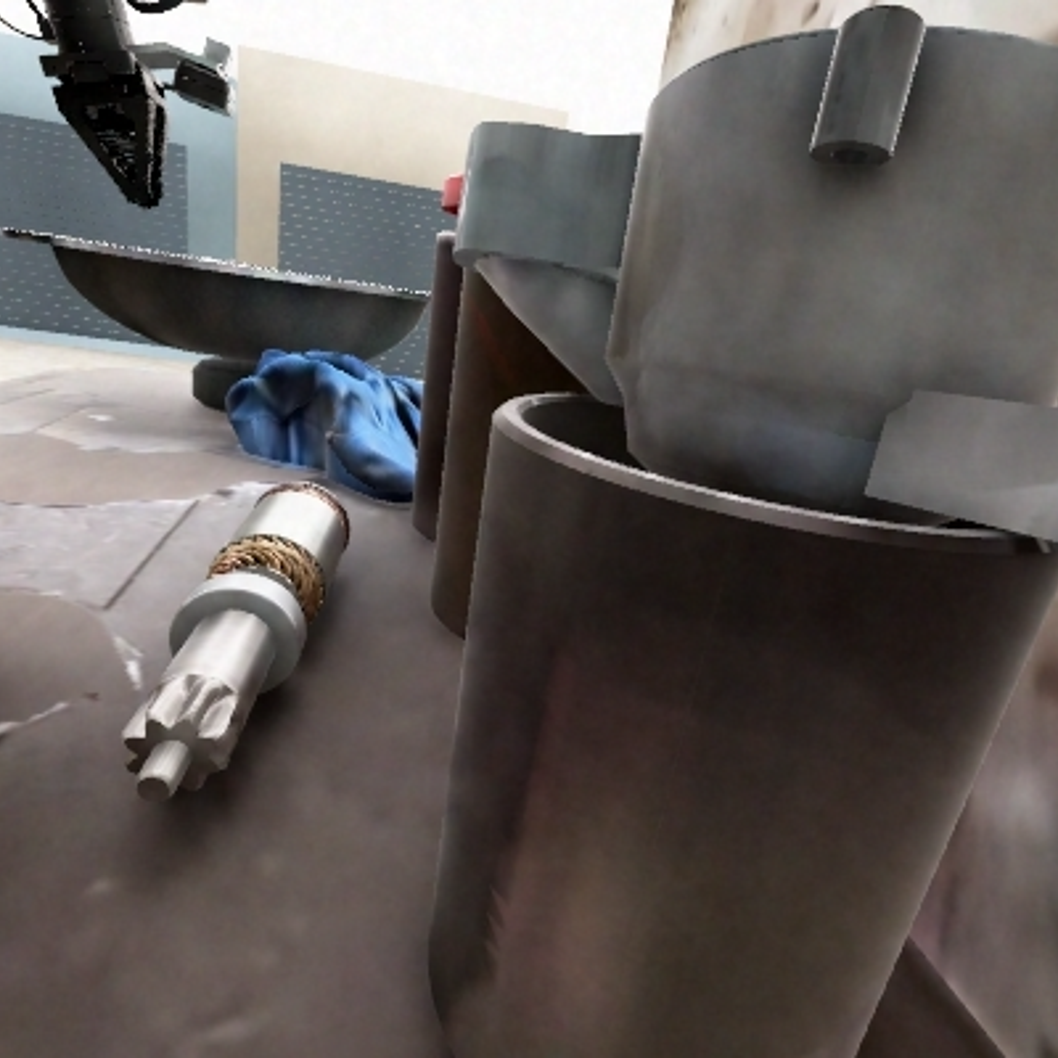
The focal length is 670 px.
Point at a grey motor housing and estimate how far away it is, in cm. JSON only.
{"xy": [847, 297], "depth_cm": 8.6}
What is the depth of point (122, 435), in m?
0.51
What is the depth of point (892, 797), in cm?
9.0
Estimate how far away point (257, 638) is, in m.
0.21
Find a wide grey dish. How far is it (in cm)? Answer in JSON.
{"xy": [231, 316], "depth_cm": 54.2}
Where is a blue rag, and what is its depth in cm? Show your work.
Position in the image: (353, 406)
Opposite edges: (312, 467), (352, 357)
Size in pixels = √((352 - 312)² + (467 - 357)²) = 117 px
Physical size ≈ 8.7 cm
Distance = focal length · physical size / size in pixels = 670 · 8.7 / 117 = 49.8 cm
